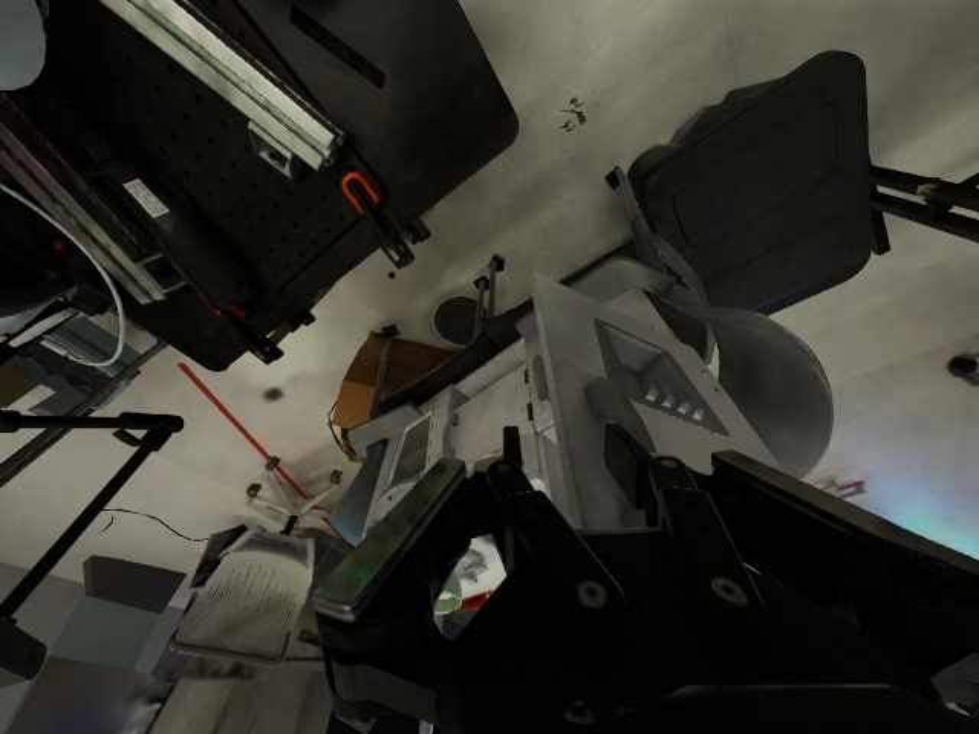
How far do I shift left or right to line up with the spot at pixel (684, 386)?
right 0.16 meters

Give the lateral move that would center the gripper on the spot at pixel (231, 118).
left 0.29 meters

how do i move the hand so it points straight at the spot at pixel (406, 162), left/right and up/down
left 0.13 meters / up 0.20 meters

Give the along-axis distance from the fingertip plane to the spot at pixel (684, 386).
~0.18 meters

